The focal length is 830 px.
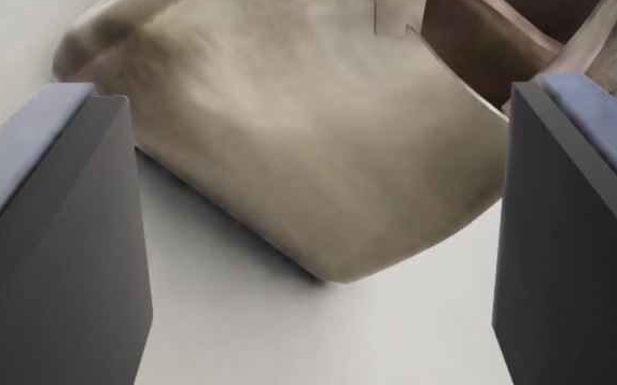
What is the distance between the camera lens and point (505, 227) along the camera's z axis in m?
0.072

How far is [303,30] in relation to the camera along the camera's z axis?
0.356 m

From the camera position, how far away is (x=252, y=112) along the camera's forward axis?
16.44 inches

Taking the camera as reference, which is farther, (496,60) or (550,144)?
(496,60)

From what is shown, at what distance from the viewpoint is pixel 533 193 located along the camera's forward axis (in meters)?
0.063

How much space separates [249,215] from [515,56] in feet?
0.608

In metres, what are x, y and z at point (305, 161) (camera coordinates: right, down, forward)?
(-0.002, -0.016, 0.439)

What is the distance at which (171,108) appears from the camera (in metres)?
0.451

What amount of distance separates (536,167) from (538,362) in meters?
0.015

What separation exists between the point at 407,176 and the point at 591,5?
17.8 cm

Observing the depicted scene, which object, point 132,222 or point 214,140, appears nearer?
point 132,222

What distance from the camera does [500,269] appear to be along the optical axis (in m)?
0.075

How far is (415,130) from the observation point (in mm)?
392

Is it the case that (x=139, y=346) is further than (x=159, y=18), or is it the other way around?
(x=159, y=18)

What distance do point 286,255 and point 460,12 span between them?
200 millimetres

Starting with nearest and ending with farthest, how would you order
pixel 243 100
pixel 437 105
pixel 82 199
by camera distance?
pixel 82 199 → pixel 437 105 → pixel 243 100

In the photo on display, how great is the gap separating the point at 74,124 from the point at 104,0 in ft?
1.502

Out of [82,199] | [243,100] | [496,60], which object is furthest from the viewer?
[496,60]

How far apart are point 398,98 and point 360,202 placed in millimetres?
92

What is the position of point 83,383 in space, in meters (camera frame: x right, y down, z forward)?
(-0.015, 0.013, 0.055)

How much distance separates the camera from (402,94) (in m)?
0.374

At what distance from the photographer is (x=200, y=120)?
447 mm

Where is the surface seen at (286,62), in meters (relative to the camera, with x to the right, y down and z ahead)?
(-0.010, -0.059, 0.377)
